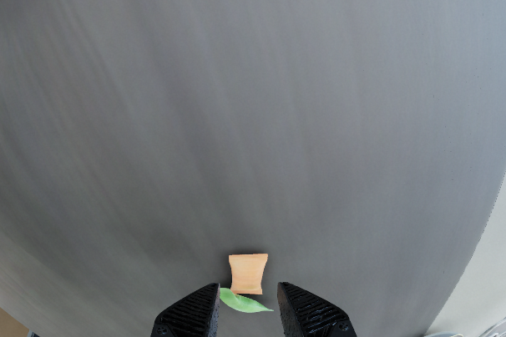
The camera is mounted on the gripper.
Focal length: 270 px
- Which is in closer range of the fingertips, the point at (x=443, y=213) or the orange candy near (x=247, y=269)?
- Between the point at (x=443, y=213) and the orange candy near (x=247, y=269), the closer to the fingers is the orange candy near (x=247, y=269).
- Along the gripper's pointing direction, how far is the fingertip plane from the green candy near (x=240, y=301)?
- Moving straight along its axis, the tool tip reaches the level of the green candy near (x=240, y=301) after 1.6 centimeters.
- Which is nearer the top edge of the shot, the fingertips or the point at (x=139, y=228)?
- The point at (x=139, y=228) is closer to the top edge than the fingertips.
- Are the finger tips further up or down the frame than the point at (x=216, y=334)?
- In the frame, the finger tips appear further up.
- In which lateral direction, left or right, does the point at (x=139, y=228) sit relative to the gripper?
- In the photo, the point at (x=139, y=228) is found to the left of the gripper.
